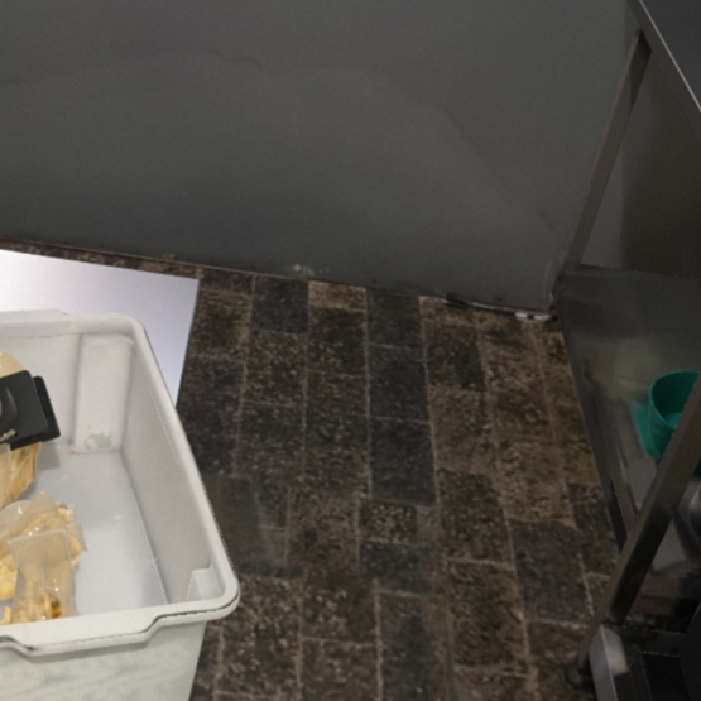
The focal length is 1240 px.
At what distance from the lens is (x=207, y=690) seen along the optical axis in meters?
2.195

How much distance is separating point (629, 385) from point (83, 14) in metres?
1.546

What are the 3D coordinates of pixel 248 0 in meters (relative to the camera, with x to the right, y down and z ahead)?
(-0.241, -0.813, 2.955)

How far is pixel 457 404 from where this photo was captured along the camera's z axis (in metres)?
3.051

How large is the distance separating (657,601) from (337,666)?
2.009 ft

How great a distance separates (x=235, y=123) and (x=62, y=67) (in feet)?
1.447

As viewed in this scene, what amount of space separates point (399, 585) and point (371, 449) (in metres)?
0.433

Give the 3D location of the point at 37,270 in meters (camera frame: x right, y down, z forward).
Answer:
(-0.424, -0.108, 1.666)

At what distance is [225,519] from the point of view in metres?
2.571

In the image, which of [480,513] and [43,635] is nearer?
[43,635]

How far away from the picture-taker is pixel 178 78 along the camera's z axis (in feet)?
10.042

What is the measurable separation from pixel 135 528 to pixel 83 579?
9.2cm

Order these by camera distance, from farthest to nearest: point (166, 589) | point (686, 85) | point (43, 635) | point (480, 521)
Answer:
point (480, 521) > point (686, 85) > point (166, 589) > point (43, 635)

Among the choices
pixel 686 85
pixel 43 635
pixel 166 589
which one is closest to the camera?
pixel 43 635

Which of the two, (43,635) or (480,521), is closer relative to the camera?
(43,635)

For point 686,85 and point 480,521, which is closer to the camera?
point 686,85

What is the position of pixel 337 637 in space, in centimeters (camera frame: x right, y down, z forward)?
(-2.4, 55.3, 235.7)

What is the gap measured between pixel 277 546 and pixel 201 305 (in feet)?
2.933

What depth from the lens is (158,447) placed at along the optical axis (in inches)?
48.69

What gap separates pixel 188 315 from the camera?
164.1 cm

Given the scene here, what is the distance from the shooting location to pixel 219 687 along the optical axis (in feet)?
7.231

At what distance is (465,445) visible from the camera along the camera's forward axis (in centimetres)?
292.3

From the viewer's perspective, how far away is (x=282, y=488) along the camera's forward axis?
8.810 ft
